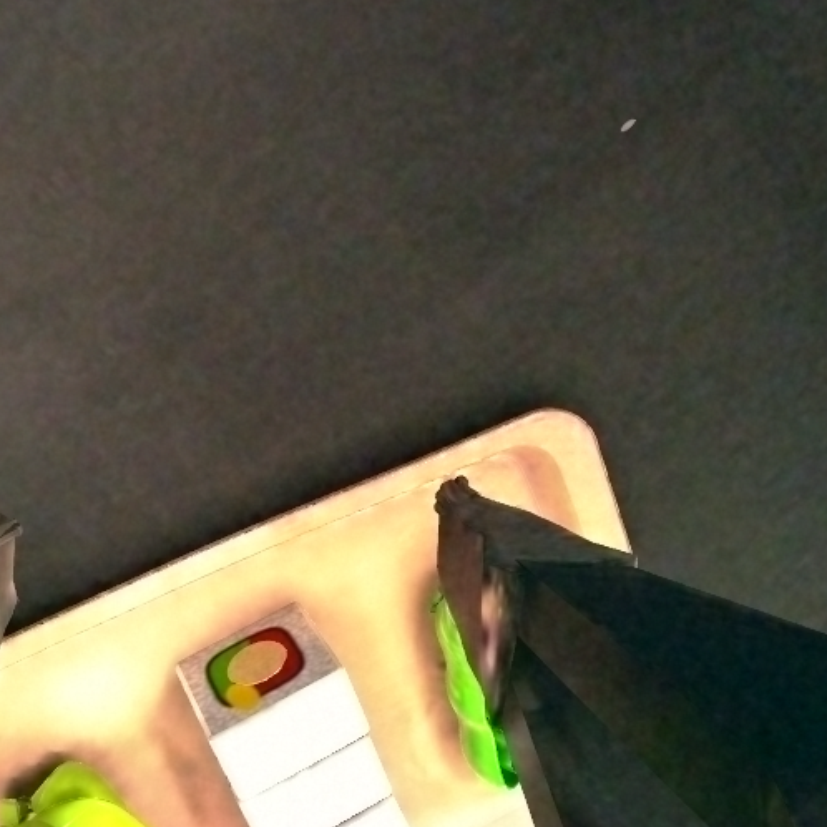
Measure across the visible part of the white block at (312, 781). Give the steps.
Real span ≈ 3.6 cm
Edge pixels: (244, 816), (375, 751)
Span in the image = sqrt((375 - 244)^2 + (816 - 751)^2) = 146 px
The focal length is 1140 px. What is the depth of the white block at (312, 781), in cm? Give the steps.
Depth = focal length * real span / span in the image = 1140 * 3.6 / 146 = 28.1 cm
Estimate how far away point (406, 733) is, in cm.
33.6
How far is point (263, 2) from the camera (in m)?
0.252
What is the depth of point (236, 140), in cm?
26.1
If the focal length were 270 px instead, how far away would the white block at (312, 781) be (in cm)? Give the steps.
Depth = focal length * real span / span in the image = 270 * 3.6 / 146 = 6.7 cm
